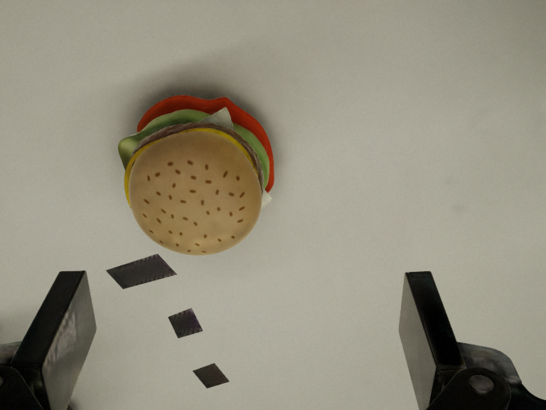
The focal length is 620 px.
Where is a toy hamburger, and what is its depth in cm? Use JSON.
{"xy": [171, 176], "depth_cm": 28.3}
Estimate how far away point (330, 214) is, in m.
0.36
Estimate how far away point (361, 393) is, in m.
0.44
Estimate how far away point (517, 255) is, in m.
0.38
